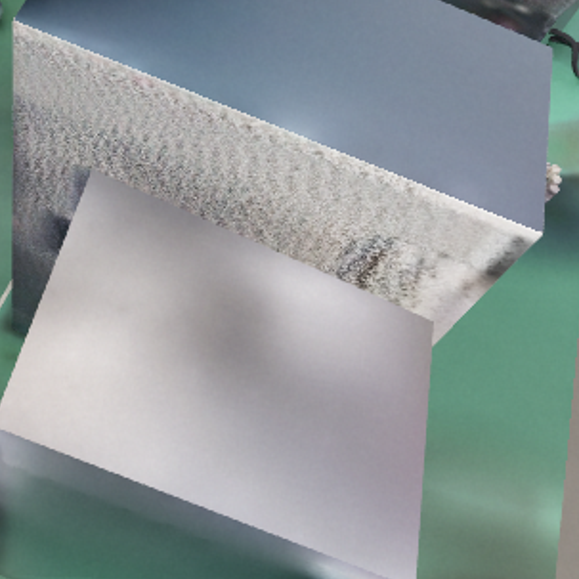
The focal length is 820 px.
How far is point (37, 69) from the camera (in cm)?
51.4
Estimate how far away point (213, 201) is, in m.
0.572
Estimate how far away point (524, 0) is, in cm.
117.1
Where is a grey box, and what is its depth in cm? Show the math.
Location: (224, 513)
Edges: (15, 363), (420, 521)
Size in the image = √((420 - 15)² + (521 - 363)²) = 435 px
Physical size ≈ 23.9 cm
Distance = focal length × physical size / size in the image = 820 × 23.9 / 435 = 45.1 cm
